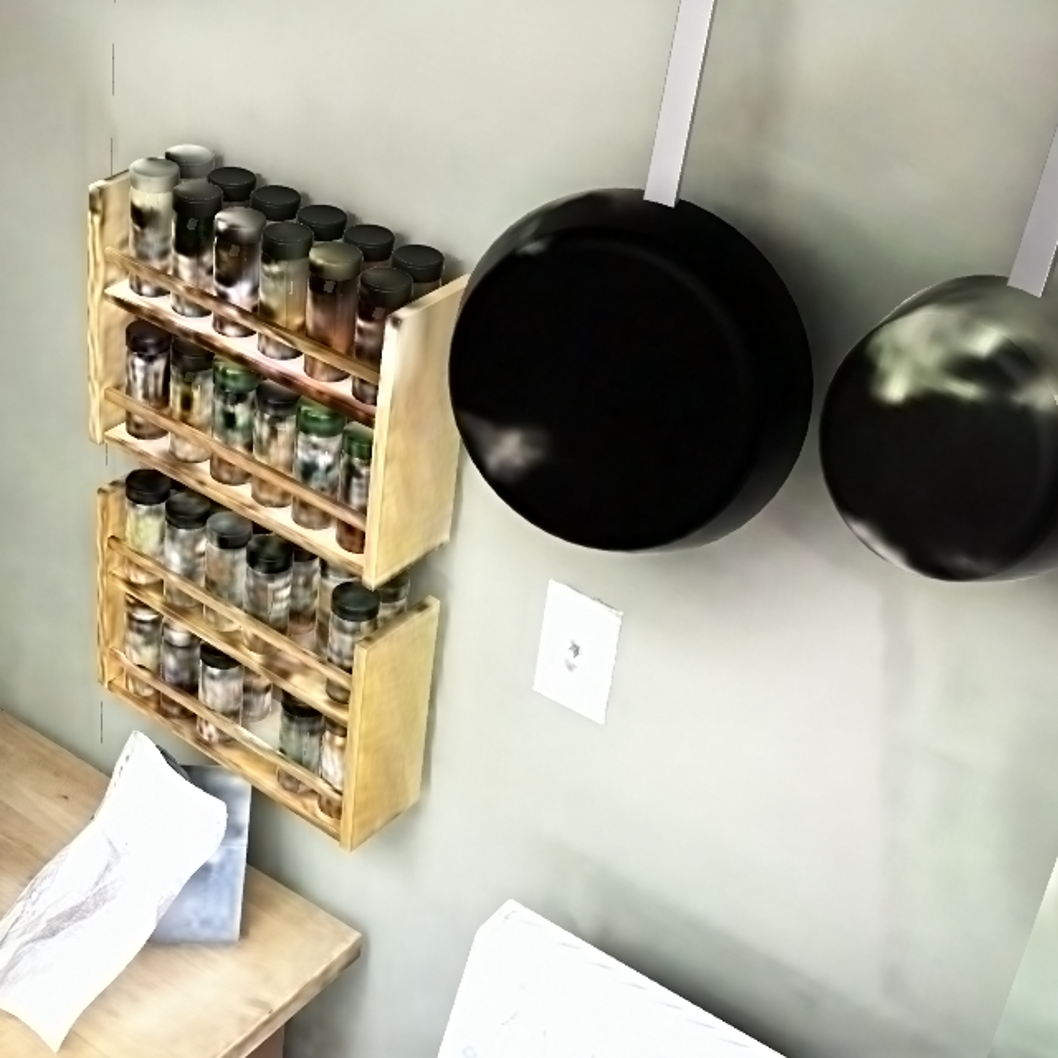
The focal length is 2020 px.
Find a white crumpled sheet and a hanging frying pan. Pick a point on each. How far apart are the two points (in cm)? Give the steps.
White crumpled sheet: pixel (57, 956), depth ≈ 179.7 cm
Hanging frying pan: pixel (625, 382), depth ≈ 131.9 cm
Offset across the image ≈ 64.3 cm
Depth offset = 179.7 - 131.9 = 47.8 cm
Straight-line distance = sqrt(offset across the image^2 + depth offset^2) = sqrt(64.3^2 + 47.8^2) = 80.1 cm
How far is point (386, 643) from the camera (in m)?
1.657
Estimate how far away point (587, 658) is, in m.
1.643
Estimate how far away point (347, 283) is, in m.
1.526
